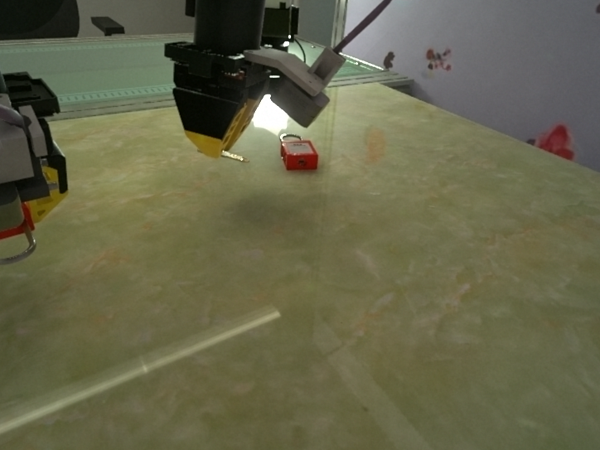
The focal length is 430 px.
depth of the red padlock at <302, 160>
Looks like 20.0 inches.
need distance the red padlock at <302, 160> to point <114, 119>
That's roughly 11.7 inches.
I want to know how far point <555, 448> is from the camera.
Point <555, 448> sits about 9.5 inches away.
In this photo, does point <114, 119> lie less than 50 inches from the point the shot was taken from? Yes or no?
Yes.
I want the one farther from the camera, point <558, 118> or point <174, 49>.
Farther: point <558, 118>
